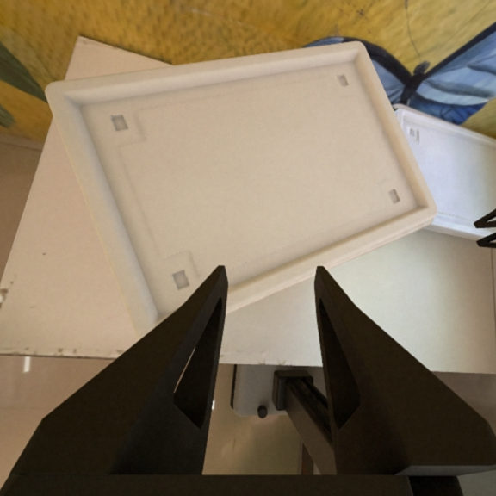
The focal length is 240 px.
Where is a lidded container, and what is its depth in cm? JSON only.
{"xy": [195, 149], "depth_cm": 30.3}
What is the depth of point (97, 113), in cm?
28.2
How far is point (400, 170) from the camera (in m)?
0.38
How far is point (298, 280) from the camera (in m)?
0.31
